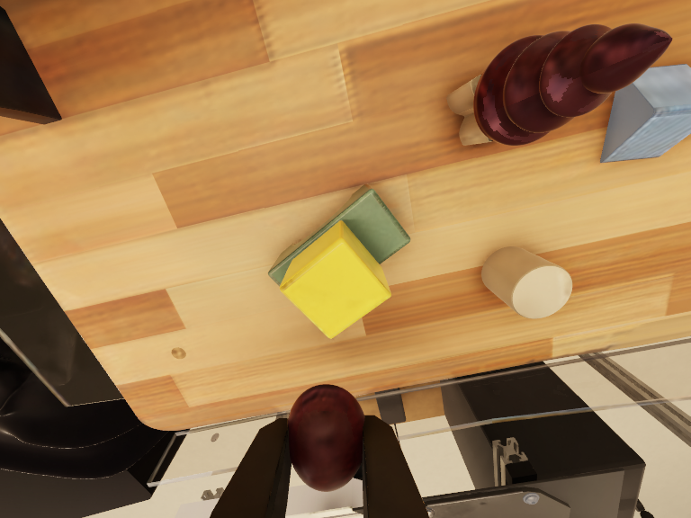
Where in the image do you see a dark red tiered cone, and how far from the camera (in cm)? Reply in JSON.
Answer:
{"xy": [537, 84], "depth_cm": 7.7}

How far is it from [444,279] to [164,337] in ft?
0.577

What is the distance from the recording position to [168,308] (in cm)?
15.9

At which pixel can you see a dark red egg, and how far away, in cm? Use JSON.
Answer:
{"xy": [318, 456], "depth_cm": 9.2}

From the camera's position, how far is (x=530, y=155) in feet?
0.436

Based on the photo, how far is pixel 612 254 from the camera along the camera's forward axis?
0.499ft

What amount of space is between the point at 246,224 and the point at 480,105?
11.8 centimetres

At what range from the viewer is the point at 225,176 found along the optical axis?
13.4 cm

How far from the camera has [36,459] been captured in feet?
0.754

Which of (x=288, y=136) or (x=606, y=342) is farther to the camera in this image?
(x=606, y=342)

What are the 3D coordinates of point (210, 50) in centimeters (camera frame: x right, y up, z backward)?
(-5.9, 9.1, -11.6)

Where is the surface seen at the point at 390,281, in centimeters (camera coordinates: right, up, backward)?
(2.6, -1.3, -15.6)

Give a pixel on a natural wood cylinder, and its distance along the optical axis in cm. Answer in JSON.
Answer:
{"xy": [528, 280], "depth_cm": 12.3}

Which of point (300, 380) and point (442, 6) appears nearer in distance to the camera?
point (442, 6)

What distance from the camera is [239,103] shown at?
4.85 inches

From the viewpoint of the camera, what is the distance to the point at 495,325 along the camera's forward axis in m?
0.167

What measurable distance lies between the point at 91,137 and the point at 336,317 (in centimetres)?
14.6

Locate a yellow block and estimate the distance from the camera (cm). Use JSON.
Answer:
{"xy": [323, 275], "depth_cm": 9.0}

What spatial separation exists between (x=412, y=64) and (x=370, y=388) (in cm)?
18.9

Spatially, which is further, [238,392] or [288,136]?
[238,392]

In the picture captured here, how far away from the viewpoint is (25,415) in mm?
219
